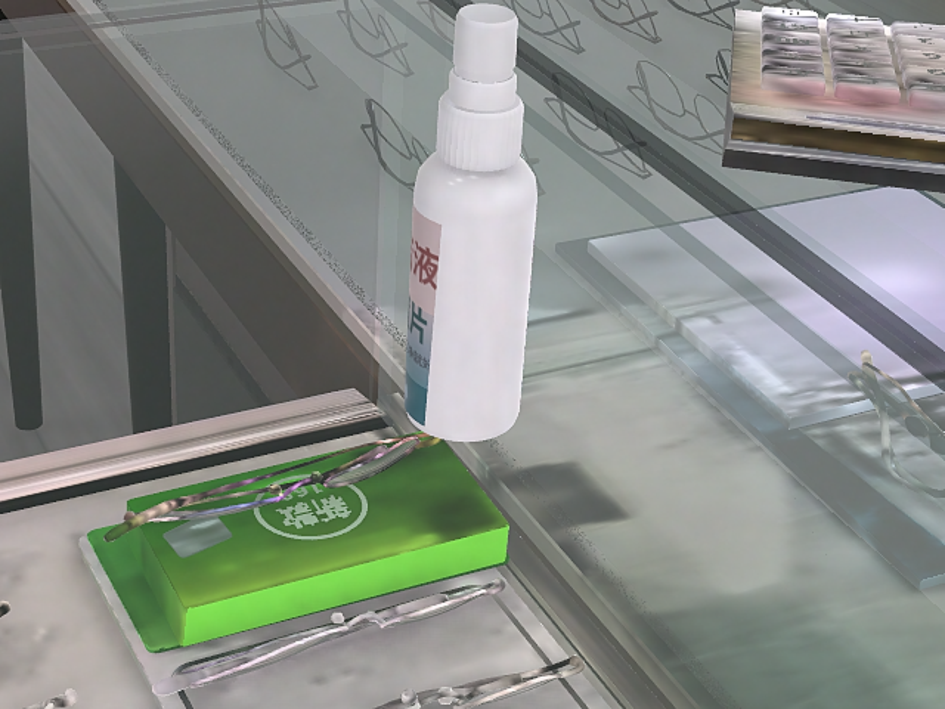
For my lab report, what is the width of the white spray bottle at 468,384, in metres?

about 0.031 metres

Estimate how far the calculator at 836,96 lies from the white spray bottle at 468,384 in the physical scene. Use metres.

about 0.239 metres

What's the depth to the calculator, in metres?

about 0.639 metres

